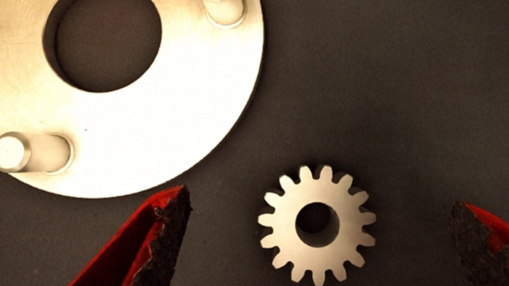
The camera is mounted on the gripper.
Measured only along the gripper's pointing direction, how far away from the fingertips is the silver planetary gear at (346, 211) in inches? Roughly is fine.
1

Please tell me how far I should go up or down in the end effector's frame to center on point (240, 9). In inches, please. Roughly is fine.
2 up

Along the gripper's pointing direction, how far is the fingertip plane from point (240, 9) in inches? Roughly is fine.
3

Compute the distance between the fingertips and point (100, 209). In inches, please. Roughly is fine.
4

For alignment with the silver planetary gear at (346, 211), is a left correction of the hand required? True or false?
false

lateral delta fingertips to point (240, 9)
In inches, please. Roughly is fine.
1 to the left

